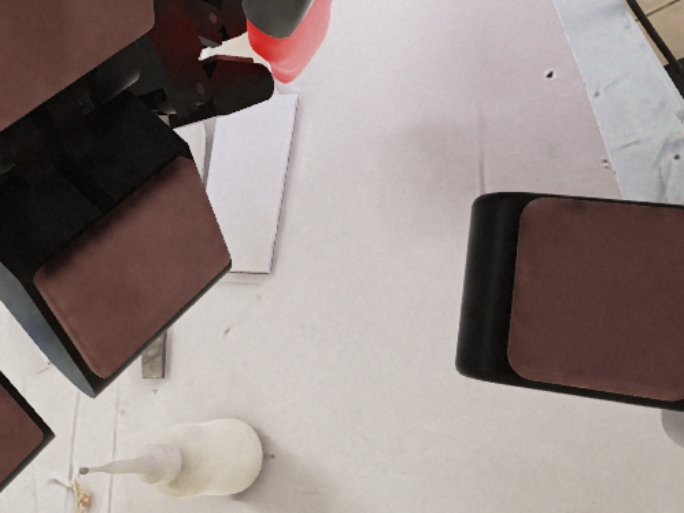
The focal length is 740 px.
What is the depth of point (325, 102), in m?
0.447
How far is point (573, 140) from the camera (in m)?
0.388
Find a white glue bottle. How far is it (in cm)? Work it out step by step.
Location: (233, 460)
Opposite edges: (202, 424), (209, 495)
Apparent size = √((209 − 202)² + (495 − 424)²) = 71 px
Real size ≈ 3.4 cm
Distance from the camera = focal length × real size / apparent size = 740 × 3.4 / 71 = 35.4 cm
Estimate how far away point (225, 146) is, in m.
0.460
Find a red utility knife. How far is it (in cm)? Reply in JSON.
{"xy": [281, 50], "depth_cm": 24.8}
